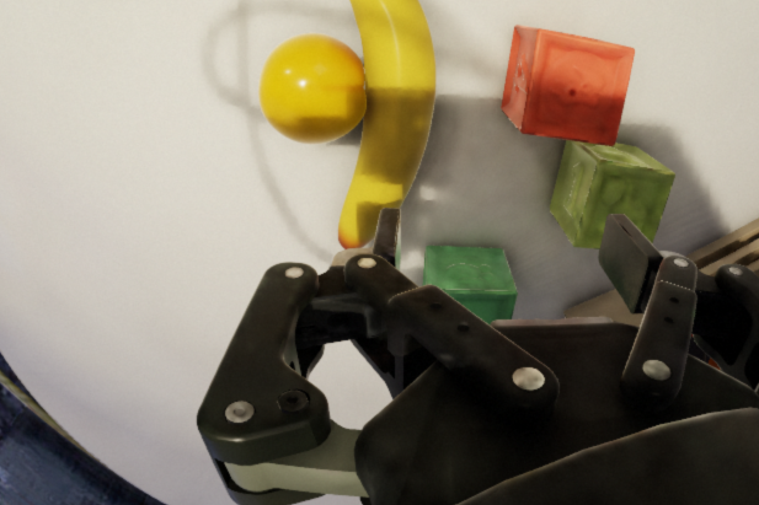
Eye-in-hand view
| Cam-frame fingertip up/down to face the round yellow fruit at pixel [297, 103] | Up. |
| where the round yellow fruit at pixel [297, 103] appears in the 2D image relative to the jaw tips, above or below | Above. |
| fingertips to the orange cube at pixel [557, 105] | 0.080 m. |
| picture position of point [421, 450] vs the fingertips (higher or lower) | Lower. |
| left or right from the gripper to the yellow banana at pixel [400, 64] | Left. |
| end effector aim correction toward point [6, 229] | Left: 0.424 m; down: 0.067 m. |
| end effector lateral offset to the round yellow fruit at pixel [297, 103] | Left: 0.092 m. |
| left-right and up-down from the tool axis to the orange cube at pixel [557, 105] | Right: 0.038 m; up: 0.036 m. |
